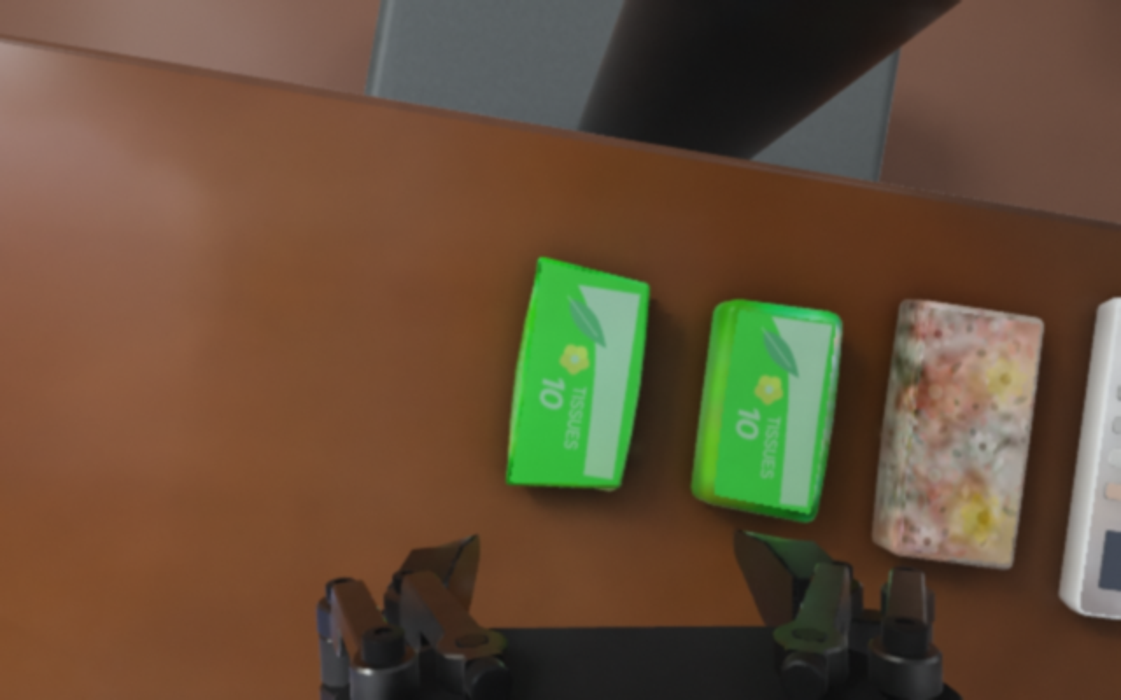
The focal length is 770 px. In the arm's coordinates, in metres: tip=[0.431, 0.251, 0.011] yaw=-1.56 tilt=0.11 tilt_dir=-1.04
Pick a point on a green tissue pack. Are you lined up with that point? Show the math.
Green tissue pack: at (550, 396)
Spot straight below the gripper: (577, 491)
Offset right in the picture ~ -0.012 m
Offset up in the picture ~ 0.040 m
Picture right, in the arm's axes = (cos(yaw), sin(yaw)) = (cos(-1.56), sin(-1.56)) = (0.011, -1.000)
Picture up, in the arm's axes = (-sin(yaw), cos(yaw)) = (1.000, 0.011)
Move = offset right * picture right + offset up * picture up = -0.012 * (0.011, -1.000) + 0.040 * (1.000, 0.011) = (0.040, 0.012) m
Target = tip + move = (0.431, 0.251) + (0.040, 0.012) = (0.471, 0.263) m
Distance to move = sqrt(0.040**2 + 0.012**2) = 0.042 m
Lined up (within 0.02 m)? 0.042 >= 0.02, so no
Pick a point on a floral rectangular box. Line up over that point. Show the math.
Floral rectangular box: at (948, 380)
Spot straight below the gripper: (577, 491)
Offset right in the picture ~ 0.147 m
Offset up in the picture ~ 0.042 m
Picture right, in the arm's axes = (cos(yaw), sin(yaw)) = (cos(-1.56), sin(-1.56)) = (0.011, -1.000)
Picture up, in the arm's axes = (-sin(yaw), cos(yaw)) = (1.000, 0.011)
Move = offset right * picture right + offset up * picture up = 0.147 * (0.011, -1.000) + 0.042 * (1.000, 0.011) = (0.044, -0.147) m
Target = tip + move = (0.431, 0.251) + (0.044, -0.147) = (0.475, 0.104) m
Distance to move = sqrt(0.044**2 + (-0.147)**2) = 0.153 m
Lined up to begin with (within 0.02 m)? 0.153 >= 0.02, so no
